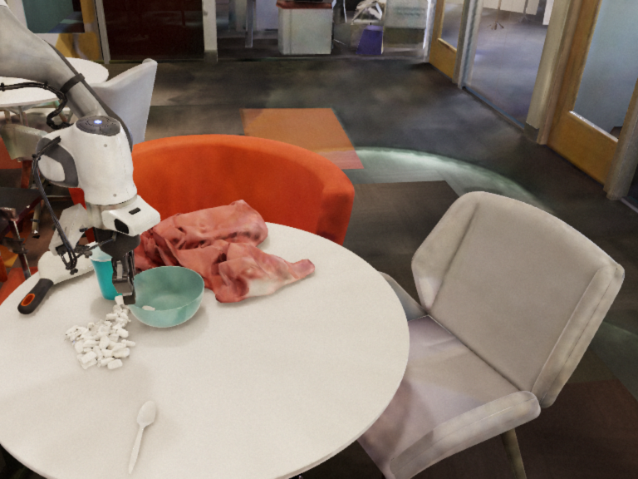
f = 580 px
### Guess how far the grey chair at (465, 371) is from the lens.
1.58 meters.

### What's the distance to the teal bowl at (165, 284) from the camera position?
1.32 meters.

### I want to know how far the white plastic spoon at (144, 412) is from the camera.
1.01 meters.

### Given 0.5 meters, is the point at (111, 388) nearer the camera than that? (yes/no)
No.

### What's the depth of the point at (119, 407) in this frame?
1.03 meters.

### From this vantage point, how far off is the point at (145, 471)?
0.91 meters.

